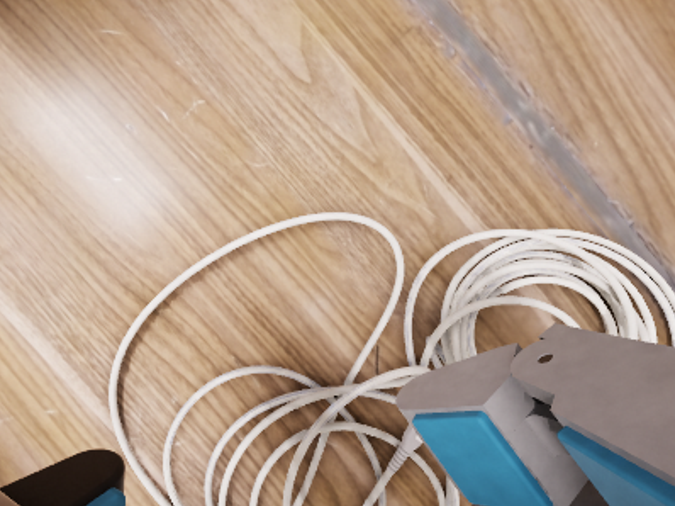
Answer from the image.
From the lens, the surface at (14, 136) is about 20.5 centimeters away.
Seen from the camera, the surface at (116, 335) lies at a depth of 24.5 centimeters.
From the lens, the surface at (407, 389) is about 11.3 centimeters away.
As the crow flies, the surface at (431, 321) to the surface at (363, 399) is 7.4 centimeters.
